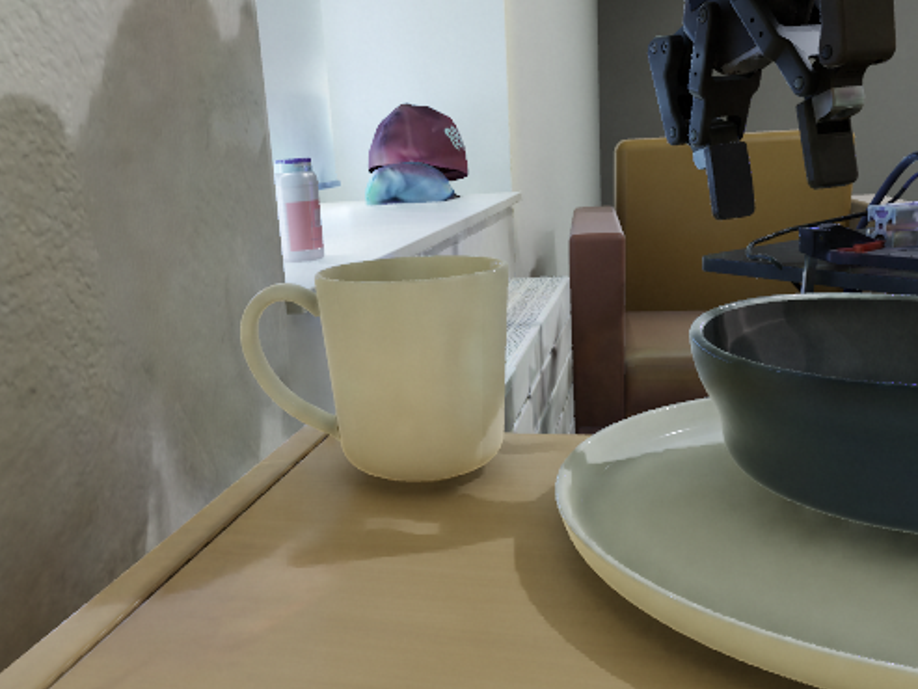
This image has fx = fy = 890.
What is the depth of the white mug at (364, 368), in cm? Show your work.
Real size ≈ 12.3 cm
Endpoints: (249, 368), (506, 368)
Apparent size = 506 − 249 = 257 px
Depth = focal length × real size ÷ apparent size = 890 × 12.3 ÷ 257 = 42.6 cm
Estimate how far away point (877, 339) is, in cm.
41.6
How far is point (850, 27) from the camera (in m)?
0.35
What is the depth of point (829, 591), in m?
0.28
